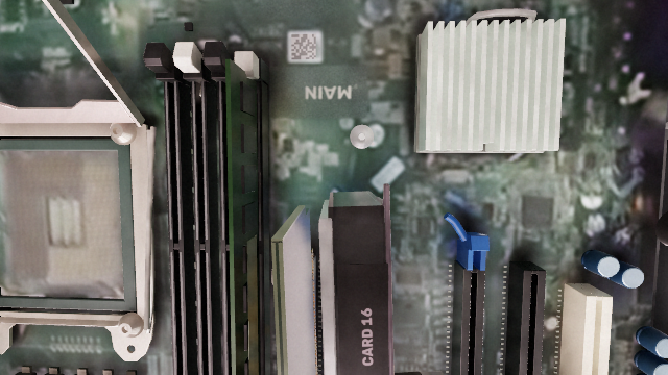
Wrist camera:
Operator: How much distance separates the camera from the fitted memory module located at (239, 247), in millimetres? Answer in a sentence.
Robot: The fitted memory module located at (239, 247) appears at a camera distance of 107 mm.
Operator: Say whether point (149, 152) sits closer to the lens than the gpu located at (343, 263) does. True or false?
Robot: False
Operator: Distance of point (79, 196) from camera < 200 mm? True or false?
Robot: True
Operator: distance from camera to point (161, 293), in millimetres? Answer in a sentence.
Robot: Measured from the camera, point (161, 293) is 139 mm away.
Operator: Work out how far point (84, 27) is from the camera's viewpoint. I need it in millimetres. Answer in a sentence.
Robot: The depth of point (84, 27) is 133 mm.
